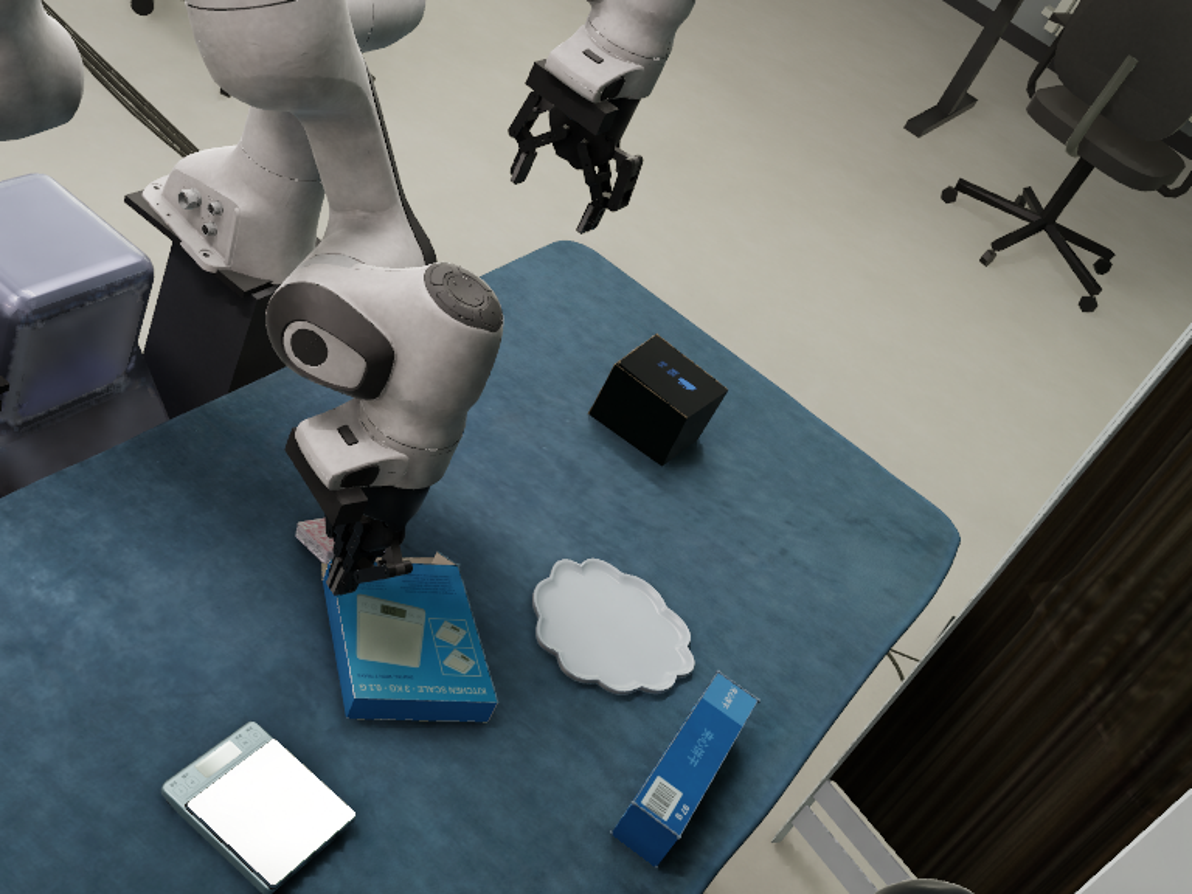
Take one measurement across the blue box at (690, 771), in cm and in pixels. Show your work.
True span ≈ 5.3 cm
Edges: (662, 753), (710, 784)
Span in pixels = sqrt((710 - 662)^2 + (784 - 753)^2) = 57 px
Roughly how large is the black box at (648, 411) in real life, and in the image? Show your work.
True span ≈ 13.3 cm
Edges: (627, 442), (687, 357)
Span in pixels = sqrt((687 - 627)^2 + (442 - 357)^2) = 104 px
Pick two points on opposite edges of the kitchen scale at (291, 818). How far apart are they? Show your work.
True span ≈ 12.7 cm
Edges: (204, 754), (313, 857)
Span in pixels = sqrt((313 - 204)^2 + (857 - 754)^2) = 150 px
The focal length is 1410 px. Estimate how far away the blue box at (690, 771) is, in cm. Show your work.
Distance from the camera = focal length * true span / span in pixels = 1410 * 5.3 / 57 = 131.1 cm
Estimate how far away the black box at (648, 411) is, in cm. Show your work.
Distance from the camera = focal length * true span / span in pixels = 1410 * 13.3 / 104 = 180.3 cm
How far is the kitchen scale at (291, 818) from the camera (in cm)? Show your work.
Distance from the camera = focal length * true span / span in pixels = 1410 * 12.7 / 150 = 119.4 cm
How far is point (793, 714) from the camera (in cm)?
151.4
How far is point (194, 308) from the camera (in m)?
1.74
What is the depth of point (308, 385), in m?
1.59
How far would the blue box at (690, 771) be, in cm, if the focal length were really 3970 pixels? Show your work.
Distance from the camera = focal length * true span / span in pixels = 3970 * 5.3 / 57 = 369.1 cm
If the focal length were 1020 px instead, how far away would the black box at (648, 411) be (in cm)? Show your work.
Distance from the camera = focal length * true span / span in pixels = 1020 * 13.3 / 104 = 130.4 cm
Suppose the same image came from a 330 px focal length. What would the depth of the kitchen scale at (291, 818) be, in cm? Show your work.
Distance from the camera = focal length * true span / span in pixels = 330 * 12.7 / 150 = 27.9 cm
